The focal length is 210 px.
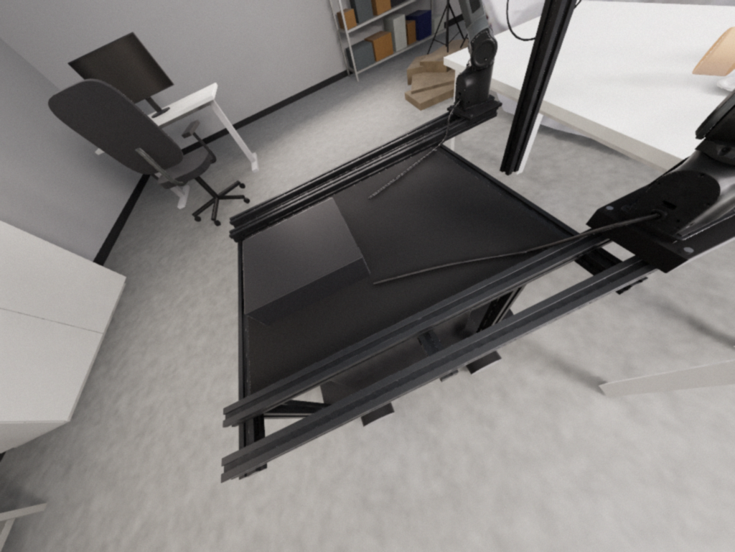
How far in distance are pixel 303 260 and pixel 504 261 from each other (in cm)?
40.6

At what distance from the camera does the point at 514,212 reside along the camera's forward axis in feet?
1.54

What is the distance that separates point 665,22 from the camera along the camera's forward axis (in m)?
0.65

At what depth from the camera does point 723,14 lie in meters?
0.59

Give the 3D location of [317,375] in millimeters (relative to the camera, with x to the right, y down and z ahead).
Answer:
(-85, 170, 365)

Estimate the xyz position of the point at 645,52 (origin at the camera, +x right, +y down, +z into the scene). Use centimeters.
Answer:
(77.4, -62.0, 59.4)

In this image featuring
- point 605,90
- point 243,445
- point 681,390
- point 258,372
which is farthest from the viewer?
point 681,390

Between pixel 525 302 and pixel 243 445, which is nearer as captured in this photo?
pixel 243 445

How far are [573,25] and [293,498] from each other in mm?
2130

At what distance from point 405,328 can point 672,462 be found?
1.07 metres

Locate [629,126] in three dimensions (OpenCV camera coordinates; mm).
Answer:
(570, -325, 466)

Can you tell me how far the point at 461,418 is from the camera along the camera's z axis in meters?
0.86

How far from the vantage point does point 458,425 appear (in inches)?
33.70

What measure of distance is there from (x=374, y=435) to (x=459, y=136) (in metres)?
1.56

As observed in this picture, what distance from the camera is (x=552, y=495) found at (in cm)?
70.1

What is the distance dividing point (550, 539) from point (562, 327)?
714 millimetres

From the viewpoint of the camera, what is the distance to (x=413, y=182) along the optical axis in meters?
0.61

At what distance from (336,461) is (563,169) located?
2.11 m

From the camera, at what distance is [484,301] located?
0.38m

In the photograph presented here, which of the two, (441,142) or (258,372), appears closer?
(258,372)

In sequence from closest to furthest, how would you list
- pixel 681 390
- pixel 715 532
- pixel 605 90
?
pixel 605 90
pixel 715 532
pixel 681 390

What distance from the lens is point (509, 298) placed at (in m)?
0.45

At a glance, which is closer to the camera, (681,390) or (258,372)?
(258,372)
